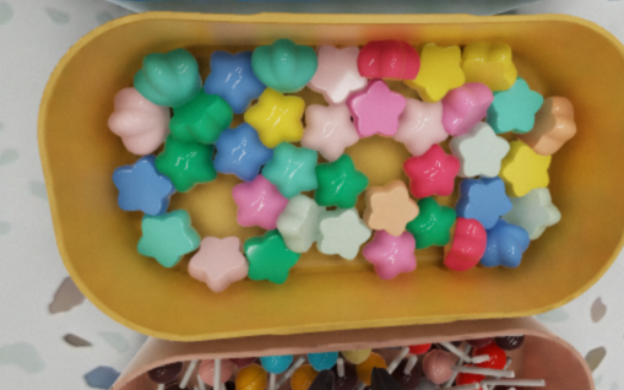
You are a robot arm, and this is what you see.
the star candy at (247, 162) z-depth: 5.8 inches.
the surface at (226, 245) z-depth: 6.4 inches.
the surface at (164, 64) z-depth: 5.3 inches.
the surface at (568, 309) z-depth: 7.4 inches.
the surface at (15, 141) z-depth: 6.2 inches.
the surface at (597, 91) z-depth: 5.3 inches.
